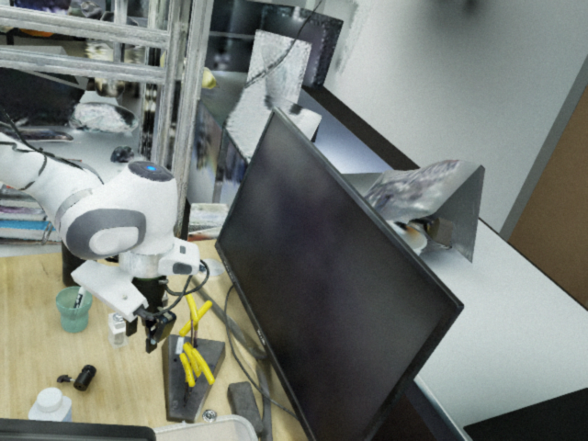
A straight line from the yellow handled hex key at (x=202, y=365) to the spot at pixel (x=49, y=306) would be 19.1 inches long.
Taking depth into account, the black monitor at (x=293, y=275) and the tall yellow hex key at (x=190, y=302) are 8.9 inches apart.
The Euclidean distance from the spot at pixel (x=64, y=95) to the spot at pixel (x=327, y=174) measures 54.0 inches.
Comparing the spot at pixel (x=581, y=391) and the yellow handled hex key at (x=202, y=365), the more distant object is the spot at pixel (x=581, y=391).
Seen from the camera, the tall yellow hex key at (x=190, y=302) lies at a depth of 40.7 inches.
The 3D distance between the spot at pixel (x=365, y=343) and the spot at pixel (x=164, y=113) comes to 38.6 inches.
